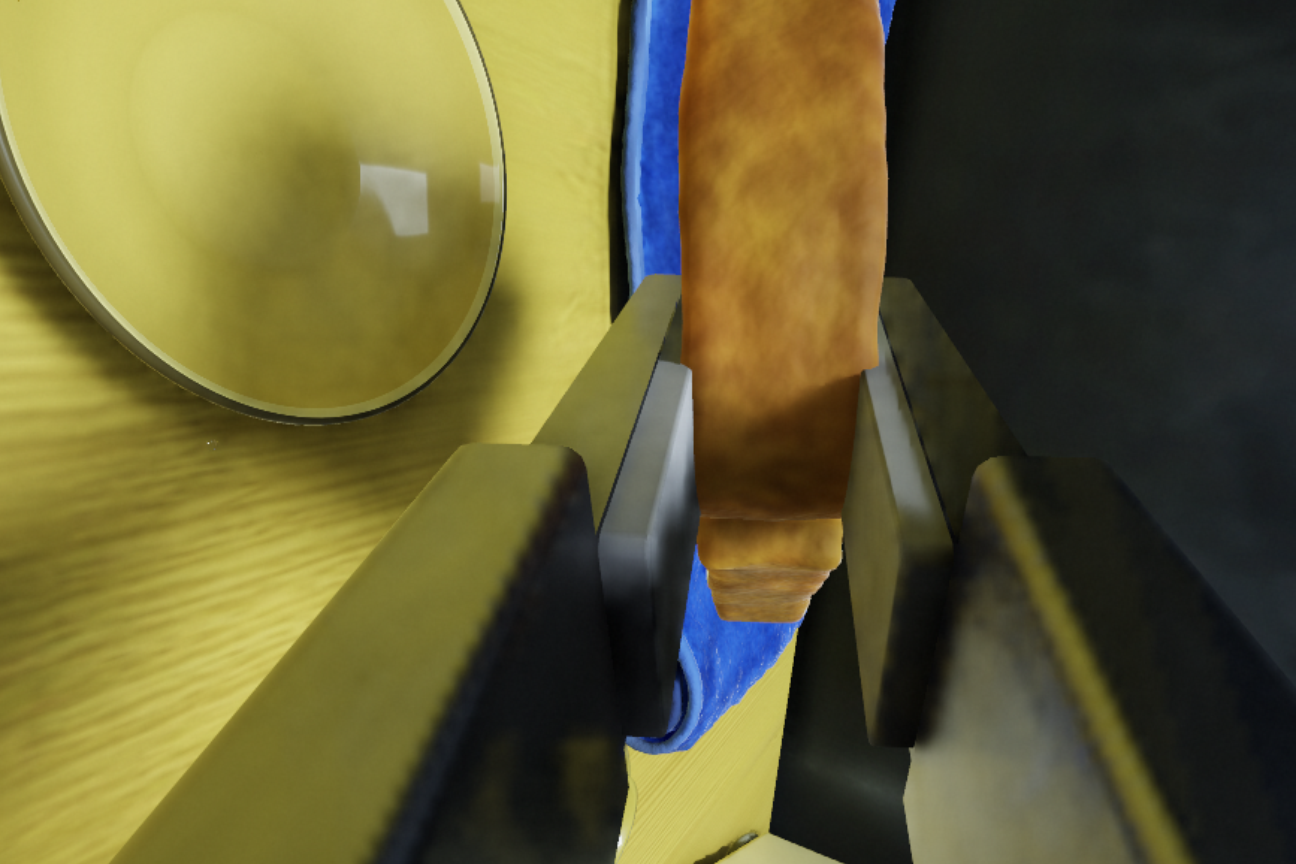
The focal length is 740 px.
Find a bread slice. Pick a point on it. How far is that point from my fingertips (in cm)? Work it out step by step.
Where the fingertips would meet: at (774, 356), depth: about 8.6 cm
Bread slice: at (815, 57), depth: about 6.1 cm
Ahead = object depth - fingertip depth = 6.1 - 8.6 = -2.5 cm
Right of the fingertips: about 0.2 cm
Down from the fingertips: about -1.9 cm
Distance = sqrt(ahead^2 + right^2 + down^2) = sqrt((-2.5)^2 + 0.2^2 + (-1.9)^2) = 3.1 cm
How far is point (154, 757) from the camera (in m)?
0.147
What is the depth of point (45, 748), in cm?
12.9
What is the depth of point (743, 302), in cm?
6.0
